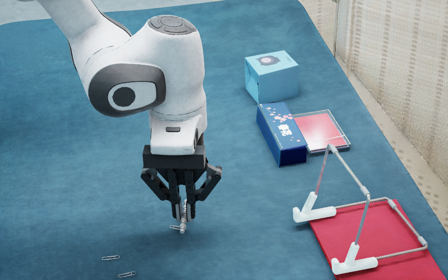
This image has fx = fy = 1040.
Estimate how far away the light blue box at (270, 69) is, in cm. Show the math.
Actual span: about 9.8 cm
Endpoints: (267, 53), (276, 100)
Span in the image = sqrt((276 - 267)^2 + (100 - 53)^2) = 48 px
Distance from the camera = focal length * actual span / span in the image = 1040 * 9.8 / 48 = 212.3 cm
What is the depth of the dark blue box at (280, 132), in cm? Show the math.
Actual span: about 6.6 cm
Endpoints: (266, 140), (297, 125)
Span in the image = sqrt((297 - 266)^2 + (140 - 125)^2) = 34 px
Distance from the camera = focal length * actual span / span in the image = 1040 * 6.6 / 34 = 201.9 cm
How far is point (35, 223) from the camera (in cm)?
171.9
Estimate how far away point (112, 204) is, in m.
1.757
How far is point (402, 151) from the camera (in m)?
2.290
